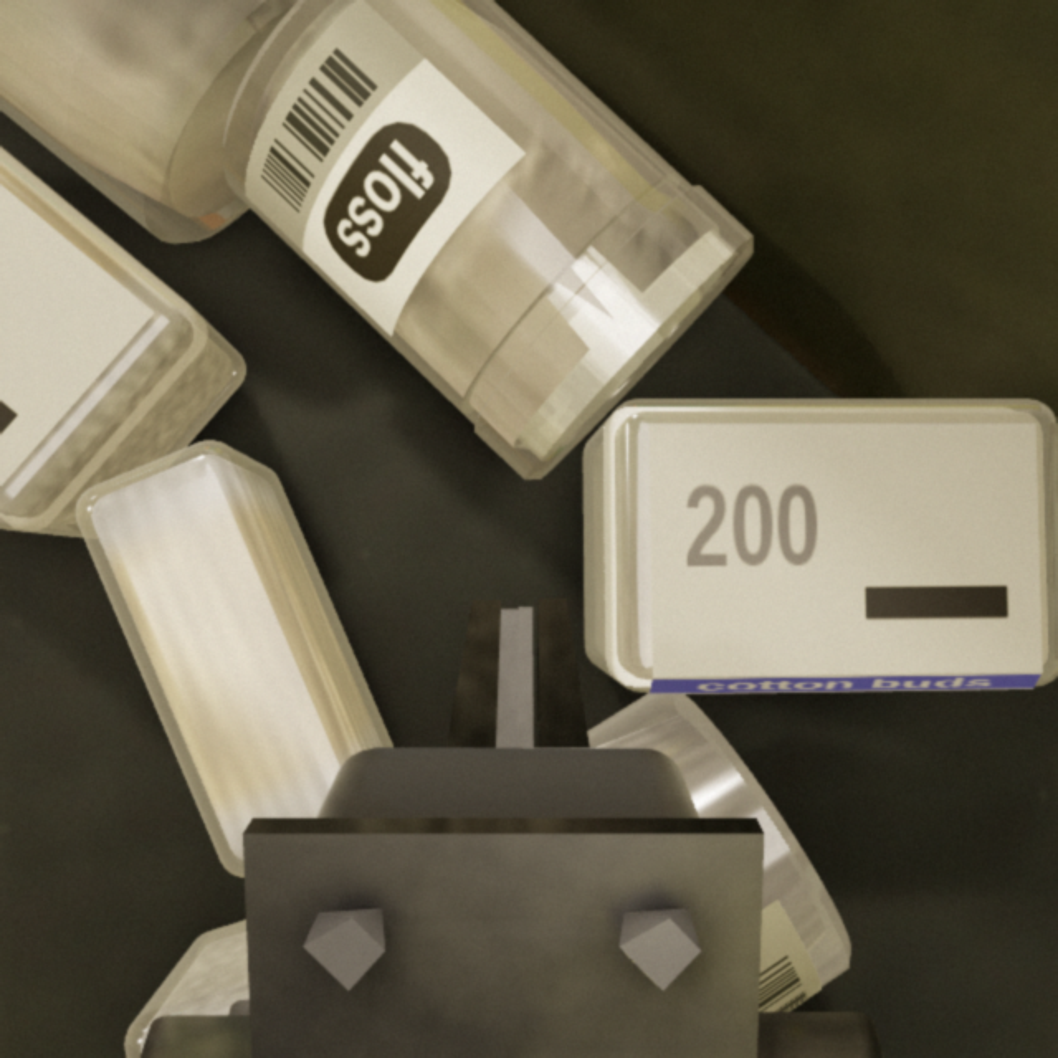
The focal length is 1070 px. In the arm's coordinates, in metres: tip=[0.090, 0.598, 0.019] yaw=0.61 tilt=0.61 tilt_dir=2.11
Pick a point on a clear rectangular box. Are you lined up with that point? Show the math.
Clear rectangular box: at (248, 600)
Where the gripper would land, going straight down: (504, 623)
Offset right in the image ≈ -0.045 m
Offset up in the image ≈ 0.006 m
Image right, in the arm's axes = (cos(yaw), sin(yaw)) = (cos(0.61), sin(0.61)) = (0.820, 0.573)
Image up, in the arm's axes = (-sin(yaw), cos(yaw)) = (-0.573, 0.820)
Move = offset right · image right + offset up · image up = -0.045 · (0.820, 0.573) + 0.006 · (-0.573, 0.820) = (-0.040, -0.021) m
Goal = tip + move = (0.090, 0.598) + (-0.040, -0.021) = (0.050, 0.577) m
Length of the move = √((-0.040)² + (-0.021)²) = 0.045 m
Lined up (within 0.02 m)? 0.045 ≥ 0.02, so no
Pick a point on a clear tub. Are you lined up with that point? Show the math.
Clear tub: at (432, 157)
Where the gripper would land, going straight down: (504, 623)
Offset right in the image ≈ -0.014 m
Offset up in the image ≈ 0.079 m
Image right, in the arm's axes = (cos(yaw), sin(yaw)) = (cos(0.61), sin(0.61)) = (0.820, 0.573)
Image up, in the arm's axes = (-sin(yaw), cos(yaw)) = (-0.573, 0.820)
Move = offset right · image right + offset up · image up = -0.014 · (0.820, 0.573) + 0.079 · (-0.573, 0.820) = (-0.057, 0.057) m
Goal = tip + move = (0.090, 0.598) + (-0.057, 0.057) = (0.033, 0.655) m
Length of the move = √((-0.057)² + 0.057²) = 0.081 m
Lined up (within 0.02 m)? 0.081 ≥ 0.02, so no
